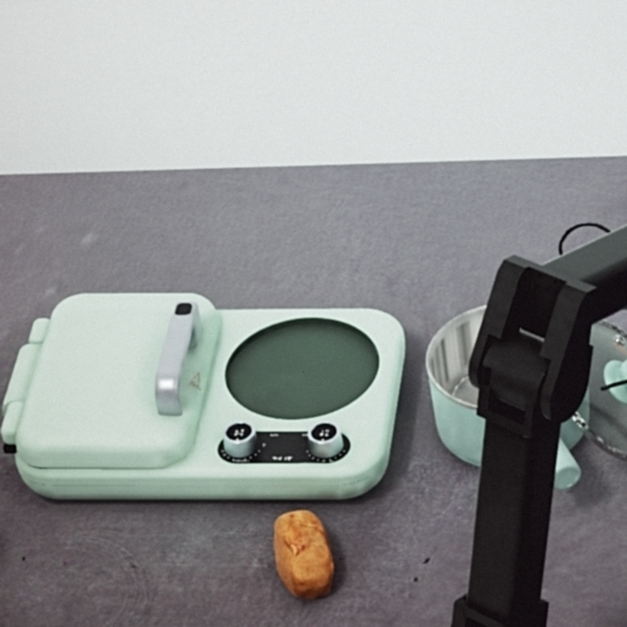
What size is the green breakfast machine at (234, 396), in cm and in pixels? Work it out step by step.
Real size ~ 39.4 cm
Endpoints: (5, 396), (397, 396)
Apparent size = 397 - 5 = 392 px
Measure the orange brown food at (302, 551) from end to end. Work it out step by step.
Real size ~ 8.8 cm
Endpoints: (295, 511), (311, 598)
Apparent size = sqrt((311 - 295)**2 + (598 - 511)**2) = 88 px
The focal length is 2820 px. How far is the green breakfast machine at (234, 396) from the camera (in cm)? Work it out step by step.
Depth = focal length * real size / apparent size = 2820 * 39.4 / 392 = 283.4 cm
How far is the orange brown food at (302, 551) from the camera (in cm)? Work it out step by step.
Depth = focal length * real size / apparent size = 2820 * 8.8 / 88 = 282.0 cm
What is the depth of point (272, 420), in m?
2.810
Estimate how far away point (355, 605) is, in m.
2.683
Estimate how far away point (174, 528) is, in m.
2.784
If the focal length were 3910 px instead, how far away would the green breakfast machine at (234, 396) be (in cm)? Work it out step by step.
Depth = focal length * real size / apparent size = 3910 * 39.4 / 392 = 393.0 cm
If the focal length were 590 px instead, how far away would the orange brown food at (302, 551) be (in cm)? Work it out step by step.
Depth = focal length * real size / apparent size = 590 * 8.8 / 88 = 59.0 cm
